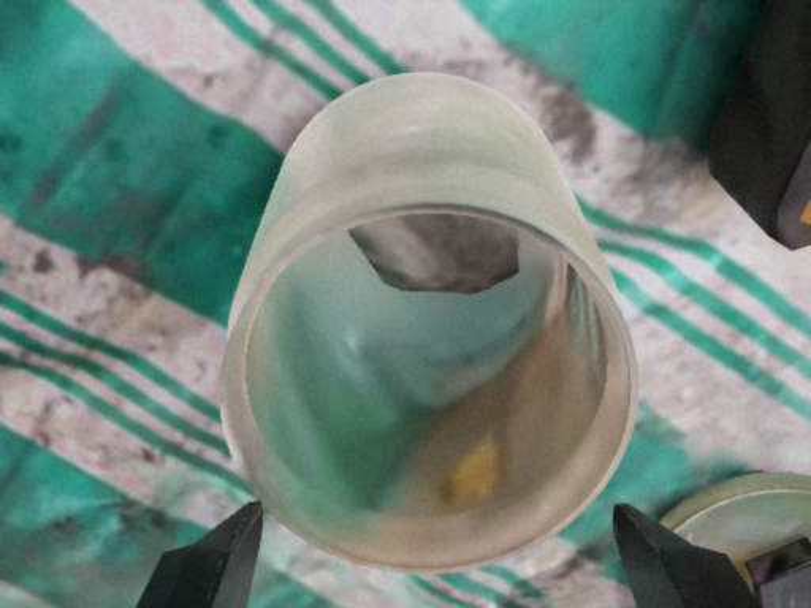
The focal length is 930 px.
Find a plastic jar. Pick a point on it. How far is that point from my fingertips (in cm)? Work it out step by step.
Where the fingertips would meet: pixel (437, 506), depth ≈ 20.6 cm
Plastic jar: pixel (312, 417), depth ≈ 31.0 cm
Forward = object depth - fingertip depth = 31.0 - 20.6 = 10.4 cm
Right of the fingertips ≈ -3.8 cm
Down from the fingertips ≈ -0.7 cm
Total distance = √(forward² + right² + down²) = √(10.4² + (-3.8)² + (-0.7)²) = 11.1 cm
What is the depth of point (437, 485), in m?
0.300
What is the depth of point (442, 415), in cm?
33.5
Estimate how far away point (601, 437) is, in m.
0.252
